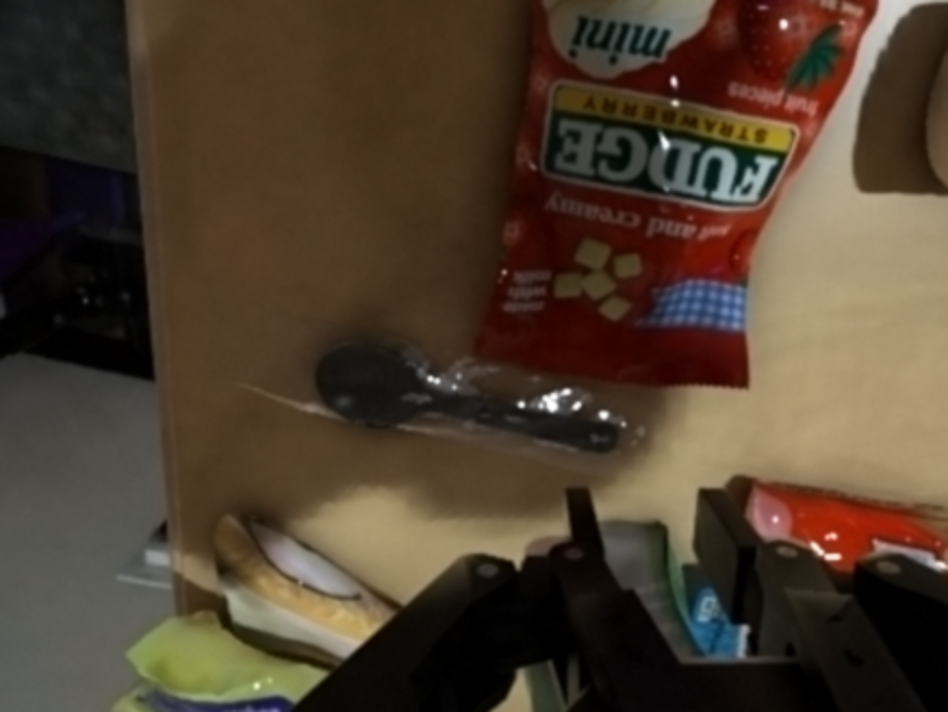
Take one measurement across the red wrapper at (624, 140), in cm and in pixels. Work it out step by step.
Real span ≈ 9.1 cm
Edges: (523, 120), (793, 174)
Span in the image = √((793 - 523)² + (174 - 120)²) = 275 px
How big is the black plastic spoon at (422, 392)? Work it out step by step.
Real span ≈ 19.3 cm
Edges: (206, 333), (646, 455)
Span in the image = √((646 - 206)² + (455 - 333)²) = 457 px
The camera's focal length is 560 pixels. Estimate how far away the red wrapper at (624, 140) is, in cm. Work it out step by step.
Depth = focal length × real span / span in the image = 560 × 9.1 / 275 = 18.5 cm
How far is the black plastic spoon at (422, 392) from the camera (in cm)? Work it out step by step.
Depth = focal length × real span / span in the image = 560 × 19.3 / 457 = 23.6 cm
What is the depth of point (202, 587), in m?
0.30
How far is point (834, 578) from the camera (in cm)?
12.0
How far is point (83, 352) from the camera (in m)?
1.00
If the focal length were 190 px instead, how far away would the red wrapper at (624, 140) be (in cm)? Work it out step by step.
Depth = focal length × real span / span in the image = 190 × 9.1 / 275 = 6.3 cm
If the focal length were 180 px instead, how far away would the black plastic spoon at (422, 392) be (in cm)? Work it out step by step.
Depth = focal length × real span / span in the image = 180 × 19.3 / 457 = 7.6 cm
